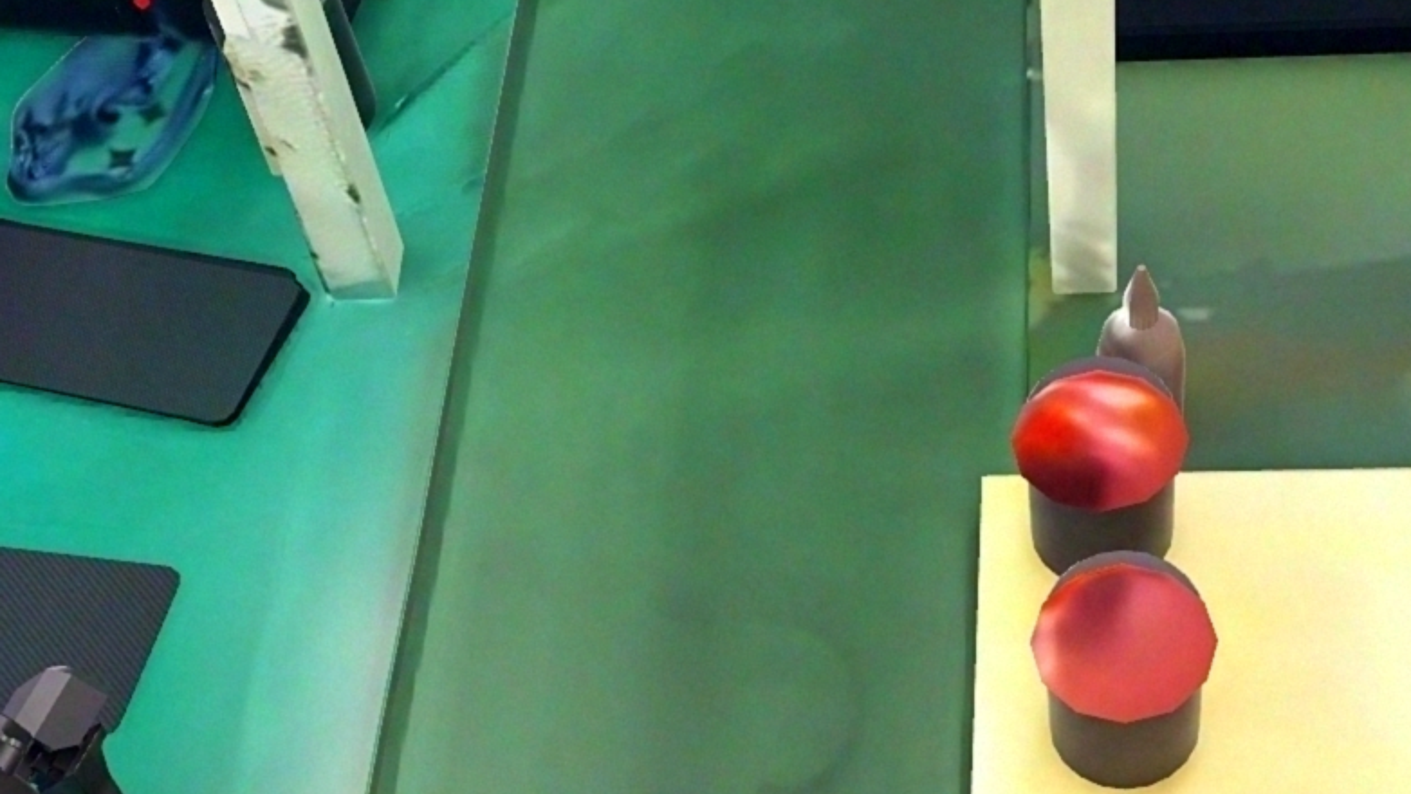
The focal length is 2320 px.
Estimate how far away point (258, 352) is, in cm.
132.0
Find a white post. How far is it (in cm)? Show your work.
Location: (316, 170)
Edges: (251, 119), (348, 86)
Apparent span = √((348 - 251)² + (119 - 86)²) = 102 px
Real span ≈ 5.7 cm
Depth = focal length × real span / apparent span = 2320 × 5.7 / 102 = 129.6 cm
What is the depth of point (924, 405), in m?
1.30
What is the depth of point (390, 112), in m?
1.43
